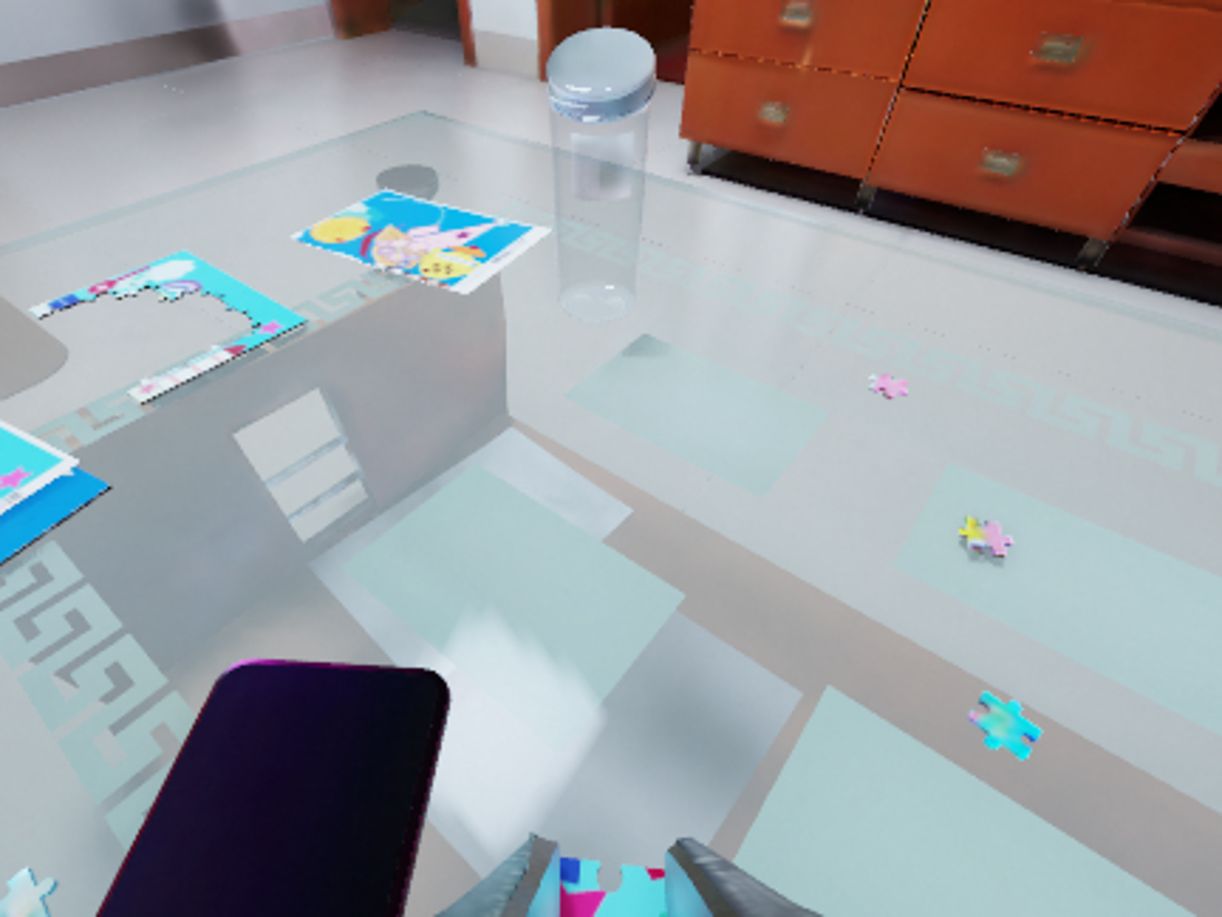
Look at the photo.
What's the grasp width for the clear jar located at (615, 171)? A rough figure will do.

2 inches

What's the distance to the blue picture card located at (459, 250) from the camera position? A rough figure will do.

17 inches

Please, the length of the clear jar located at (615, 171)? A rough figure will do.

4 inches

